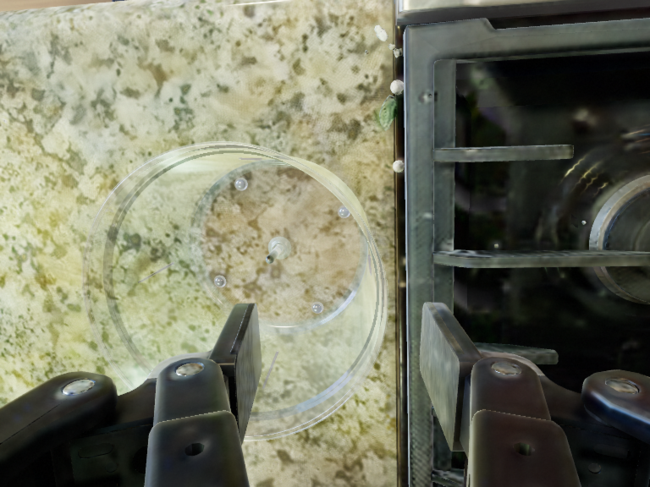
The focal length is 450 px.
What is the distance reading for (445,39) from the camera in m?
0.238

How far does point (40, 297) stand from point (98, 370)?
0.068 m

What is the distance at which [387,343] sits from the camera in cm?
30.5

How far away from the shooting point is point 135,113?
0.950 feet

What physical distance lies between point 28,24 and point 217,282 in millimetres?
200

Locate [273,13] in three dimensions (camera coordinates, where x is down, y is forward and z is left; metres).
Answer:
(-0.135, 0.267, 0.030)

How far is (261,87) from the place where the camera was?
27.7cm

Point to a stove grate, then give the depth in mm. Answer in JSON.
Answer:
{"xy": [427, 222], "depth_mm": 260}

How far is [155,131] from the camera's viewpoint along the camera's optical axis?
0.291 metres

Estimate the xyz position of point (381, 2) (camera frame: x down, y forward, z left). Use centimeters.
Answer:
(-13.8, 25.9, -3.2)

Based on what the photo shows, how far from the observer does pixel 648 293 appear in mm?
279

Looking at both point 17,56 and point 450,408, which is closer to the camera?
point 450,408

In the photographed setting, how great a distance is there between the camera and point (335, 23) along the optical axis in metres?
0.264

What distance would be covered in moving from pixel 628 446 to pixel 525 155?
0.187 metres

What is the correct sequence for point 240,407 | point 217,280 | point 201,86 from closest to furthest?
point 240,407 < point 201,86 < point 217,280

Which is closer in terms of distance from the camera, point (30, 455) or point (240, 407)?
point (30, 455)

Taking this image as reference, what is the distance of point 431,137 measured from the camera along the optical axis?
0.820 ft

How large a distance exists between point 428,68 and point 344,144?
0.214 ft
